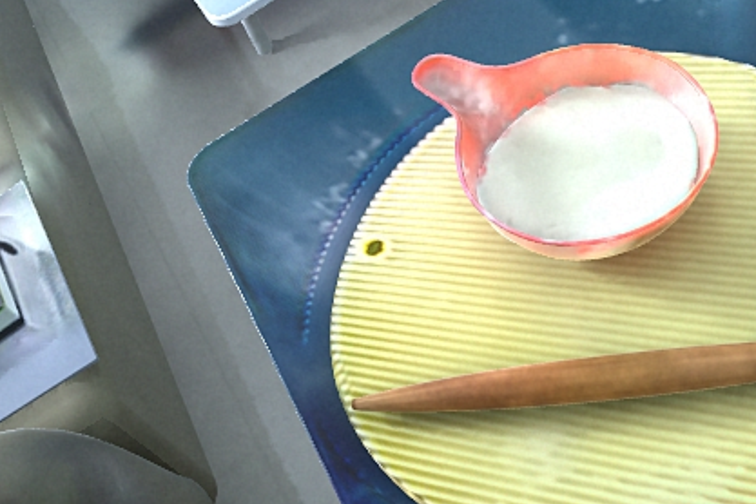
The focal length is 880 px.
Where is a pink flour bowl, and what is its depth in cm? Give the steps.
Pixel: (573, 153)
Edges: (455, 161), (717, 142)
Apparent size = √((717 - 455)² + (161 - 142)²) = 263 px
Physical size ≈ 17.2 cm
Depth = focal length · physical size / apparent size = 880 · 17.2 / 263 = 57.6 cm
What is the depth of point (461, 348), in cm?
62.0
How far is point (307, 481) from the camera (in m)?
1.530
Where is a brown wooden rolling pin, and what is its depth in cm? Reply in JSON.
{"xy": [751, 361], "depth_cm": 52.2}
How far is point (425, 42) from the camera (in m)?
0.804
